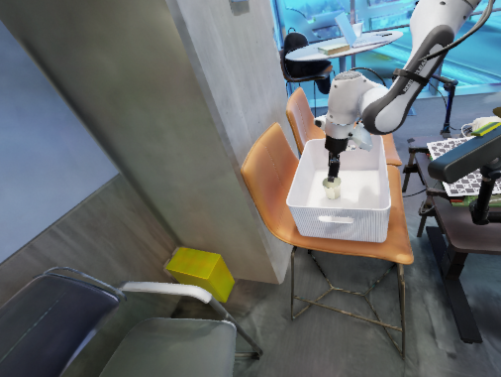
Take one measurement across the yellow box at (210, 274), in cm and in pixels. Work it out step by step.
Physical size ≈ 40.5 cm
Edge pixels: (173, 257), (233, 284)
Size in pixels = √((233 - 173)² + (284 - 257)²) = 66 px
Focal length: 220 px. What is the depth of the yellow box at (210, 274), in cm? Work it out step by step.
Distance = focal length × physical size / size in pixels = 220 × 40.5 / 66 = 135.0 cm
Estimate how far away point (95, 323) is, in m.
0.756
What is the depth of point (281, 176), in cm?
91.2
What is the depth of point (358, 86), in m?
0.593
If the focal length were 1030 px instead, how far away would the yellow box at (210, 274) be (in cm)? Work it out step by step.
Distance = focal length × physical size / size in pixels = 1030 × 40.5 / 66 = 632.0 cm
